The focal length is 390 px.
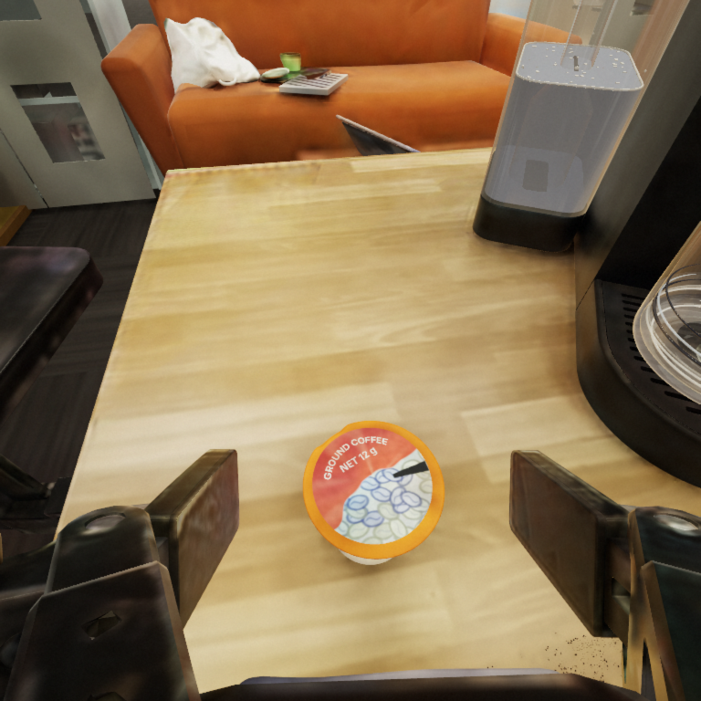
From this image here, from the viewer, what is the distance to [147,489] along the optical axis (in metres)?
0.184

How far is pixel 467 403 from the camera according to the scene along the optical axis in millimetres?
216

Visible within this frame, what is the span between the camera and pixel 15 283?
0.271 metres

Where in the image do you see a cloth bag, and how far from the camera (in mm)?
[224, 68], 1600 mm

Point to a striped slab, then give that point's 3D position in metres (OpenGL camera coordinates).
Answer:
(331, 85), at (-0.072, 1.025, -1.515)

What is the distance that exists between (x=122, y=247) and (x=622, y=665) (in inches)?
73.95

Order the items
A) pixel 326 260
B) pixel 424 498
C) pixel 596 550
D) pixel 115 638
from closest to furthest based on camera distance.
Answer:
pixel 115 638, pixel 596 550, pixel 424 498, pixel 326 260

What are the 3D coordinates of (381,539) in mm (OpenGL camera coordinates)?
(10, -62, -129)

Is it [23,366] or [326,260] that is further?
[326,260]

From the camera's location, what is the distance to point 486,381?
0.227m

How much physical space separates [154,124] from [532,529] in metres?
1.790

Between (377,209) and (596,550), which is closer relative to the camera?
(596,550)

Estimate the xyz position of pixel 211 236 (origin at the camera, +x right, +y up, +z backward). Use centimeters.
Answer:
(-11.6, 9.4, -32.6)

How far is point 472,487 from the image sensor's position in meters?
0.185

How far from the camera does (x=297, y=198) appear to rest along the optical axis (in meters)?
0.370

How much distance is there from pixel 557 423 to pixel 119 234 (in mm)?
1899

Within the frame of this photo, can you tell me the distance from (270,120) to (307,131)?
5.71 inches

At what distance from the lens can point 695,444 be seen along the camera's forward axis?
170 millimetres

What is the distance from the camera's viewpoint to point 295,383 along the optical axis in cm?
22.5

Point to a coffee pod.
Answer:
[366,465]

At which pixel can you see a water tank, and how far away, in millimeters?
(562, 65), 228 millimeters
